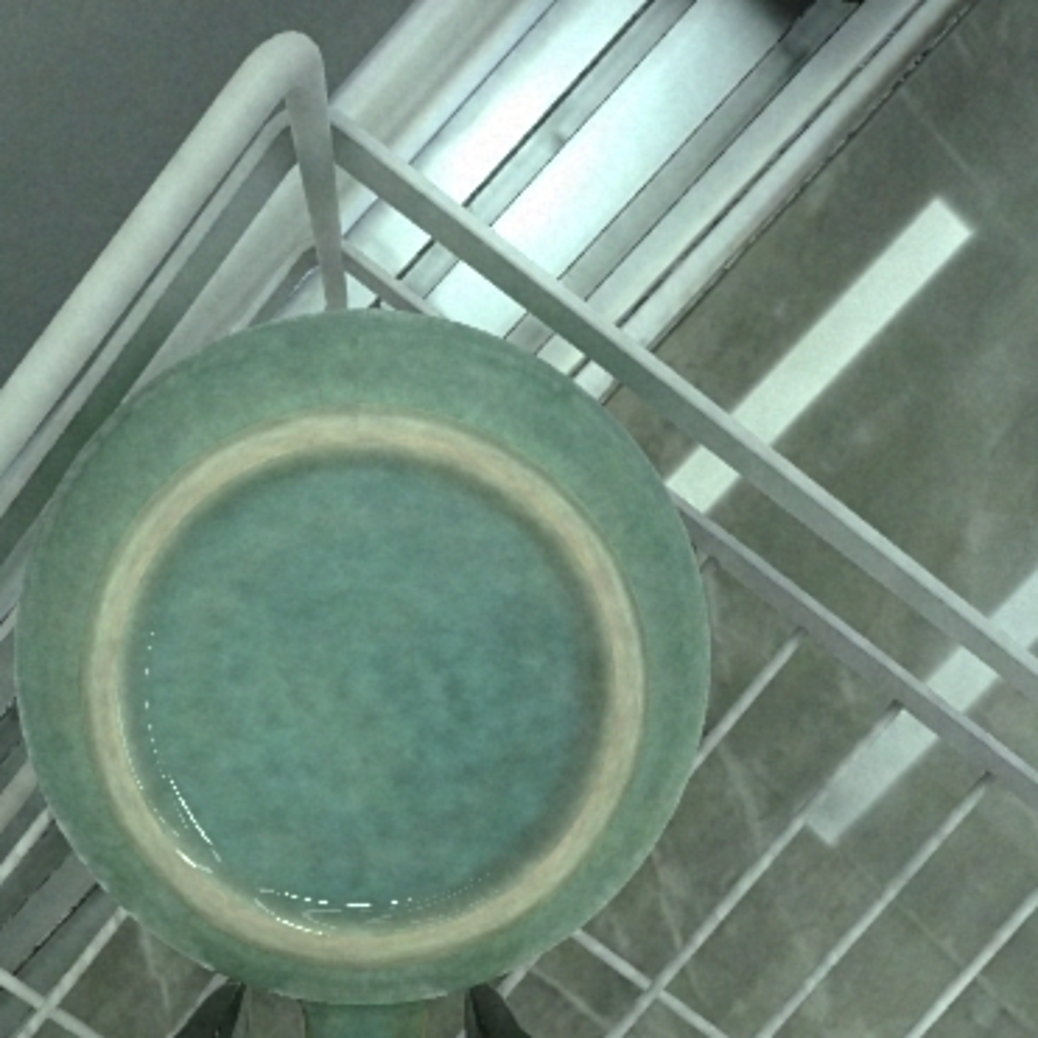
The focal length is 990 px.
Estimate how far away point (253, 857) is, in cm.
13.1
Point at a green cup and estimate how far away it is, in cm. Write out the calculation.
Pixel: (454, 712)
Edges: (134, 393), (590, 919)
Size in pixels = √((590 - 134)² + (919 - 393)²) = 696 px
True size ≈ 9.3 cm
Distance = focal length · true size / size in pixels = 990 · 9.3 / 696 = 13.2 cm
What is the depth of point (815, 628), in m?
0.21
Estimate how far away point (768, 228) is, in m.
0.25
